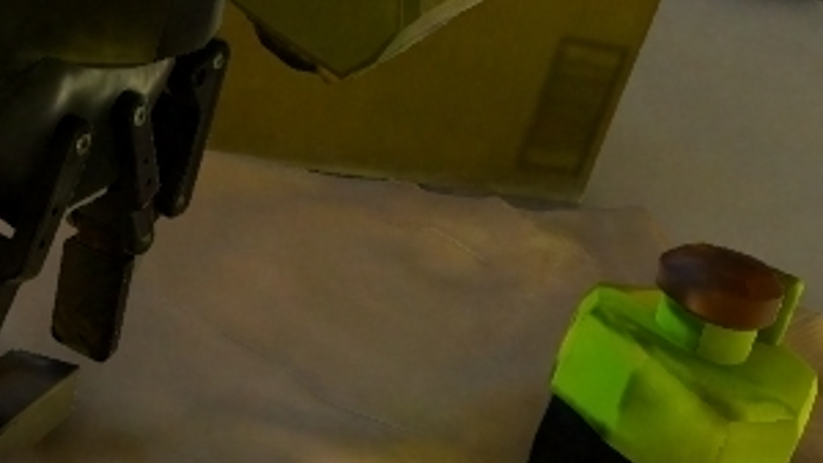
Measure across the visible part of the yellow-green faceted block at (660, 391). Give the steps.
Real size ≈ 7.9 cm
Opposite edges: (560, 344), (792, 453)
Size in the image = √((792 - 560)² + (453 - 344)²) = 256 px
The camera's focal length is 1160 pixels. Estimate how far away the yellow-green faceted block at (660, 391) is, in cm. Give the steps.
Distance = focal length × real size / size in the image = 1160 × 7.9 / 256 = 35.8 cm
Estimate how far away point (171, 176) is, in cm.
35.8
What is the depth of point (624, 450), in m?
0.36
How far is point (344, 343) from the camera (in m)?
0.44
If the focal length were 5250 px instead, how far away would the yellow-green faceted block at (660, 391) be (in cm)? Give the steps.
Distance = focal length × real size / size in the image = 5250 × 7.9 / 256 = 162.0 cm
